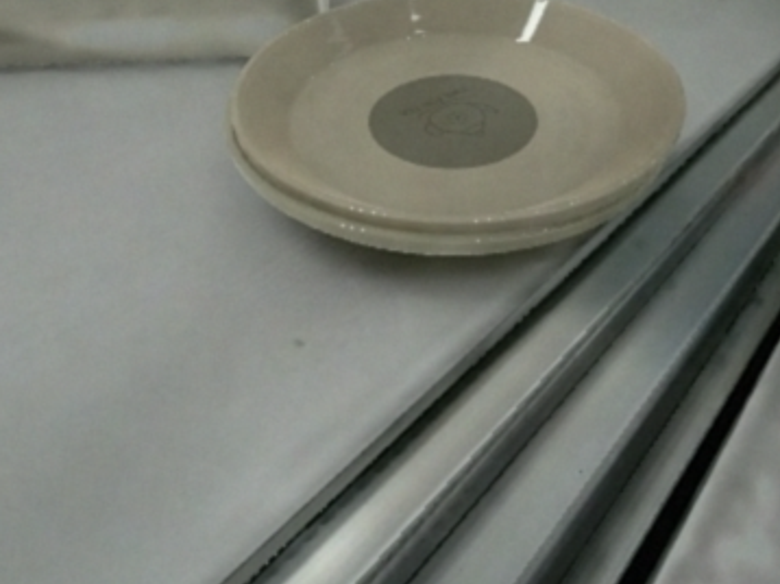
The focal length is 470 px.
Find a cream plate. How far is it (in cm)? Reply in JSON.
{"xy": [406, 134], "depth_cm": 22.8}
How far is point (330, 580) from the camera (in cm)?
12.7
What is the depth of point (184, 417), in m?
0.15
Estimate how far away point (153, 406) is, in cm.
14.9
